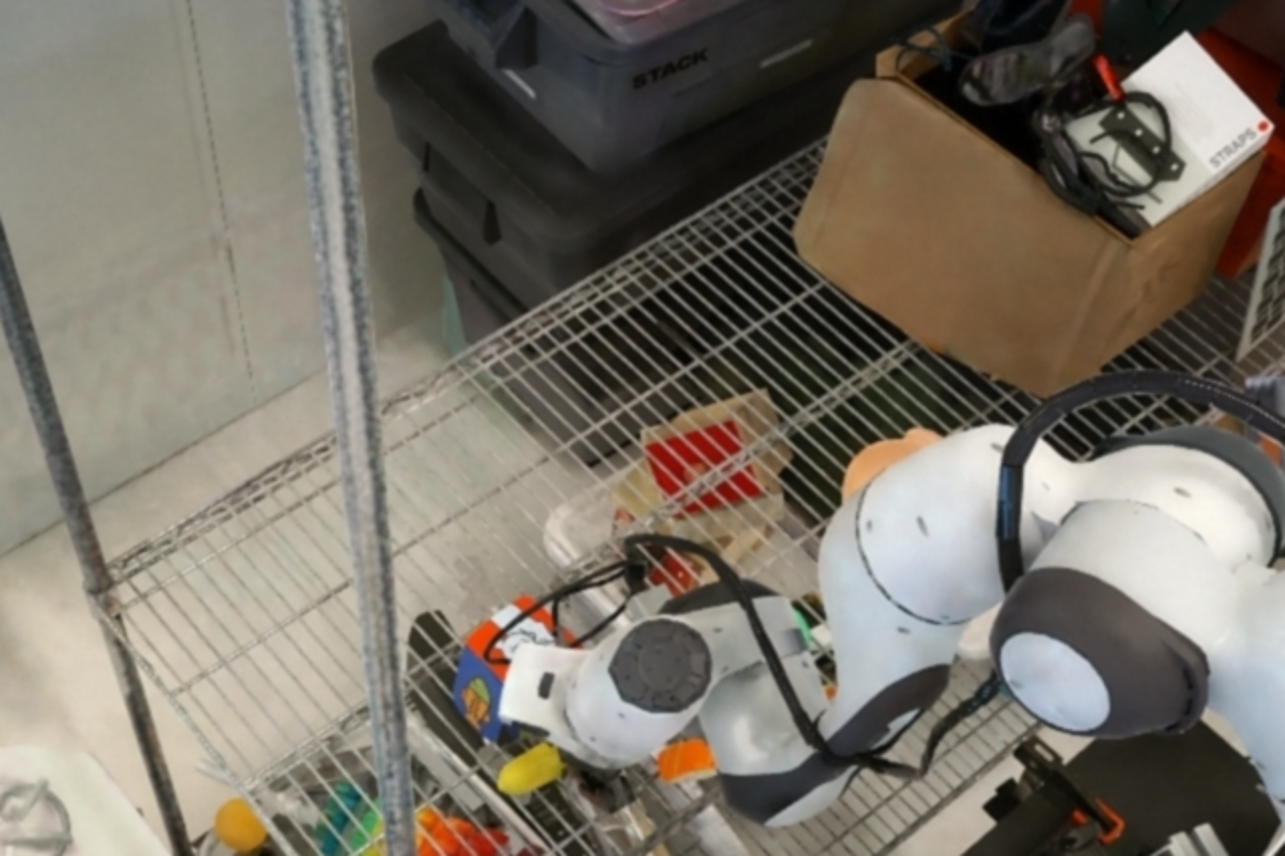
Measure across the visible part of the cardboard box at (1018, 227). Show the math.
Real size ~ 43.3 cm
Edge pixels: (821, 159), (1204, 292)
Size in pixels = sqrt((1204 - 821)**2 + (292 - 159)**2) = 405 px
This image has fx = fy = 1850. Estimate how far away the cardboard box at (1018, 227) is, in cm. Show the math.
Depth = focal length * real size / size in pixels = 1850 * 43.3 / 405 = 197.8 cm
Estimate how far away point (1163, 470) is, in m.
1.06
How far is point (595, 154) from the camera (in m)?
2.14
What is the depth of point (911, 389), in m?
2.33
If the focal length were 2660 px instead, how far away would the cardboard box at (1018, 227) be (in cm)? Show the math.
Depth = focal length * real size / size in pixels = 2660 * 43.3 / 405 = 284.4 cm
